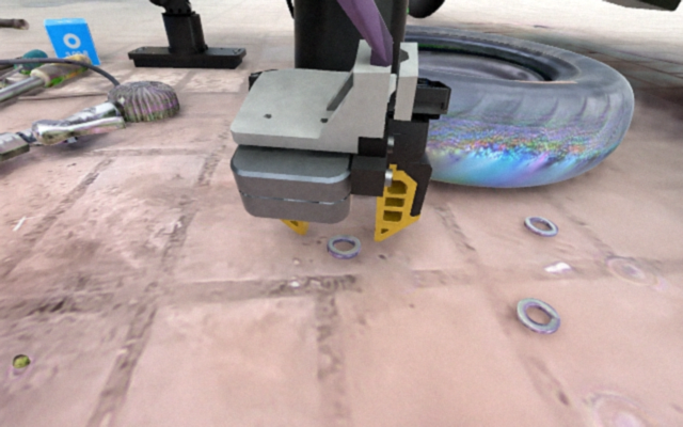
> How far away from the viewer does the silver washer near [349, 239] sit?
0.24 m
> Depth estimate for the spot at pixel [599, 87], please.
0.27 m
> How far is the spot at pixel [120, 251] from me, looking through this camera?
0.24 m
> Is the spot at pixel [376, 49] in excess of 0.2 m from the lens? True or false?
False
